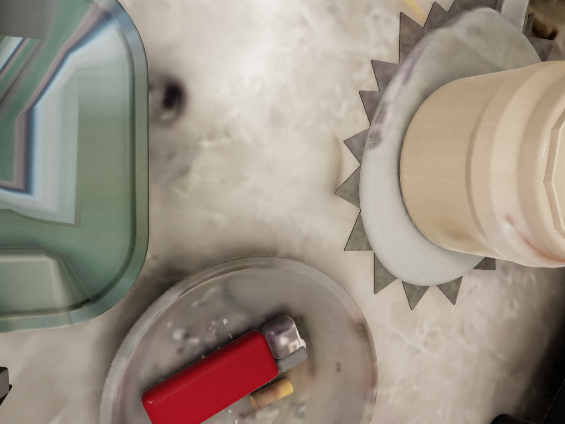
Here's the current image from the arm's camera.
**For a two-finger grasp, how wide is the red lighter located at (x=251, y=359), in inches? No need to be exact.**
1 in

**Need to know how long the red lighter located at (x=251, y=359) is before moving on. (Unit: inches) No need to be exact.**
3 in

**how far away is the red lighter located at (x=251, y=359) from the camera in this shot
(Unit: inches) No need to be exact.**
10 in

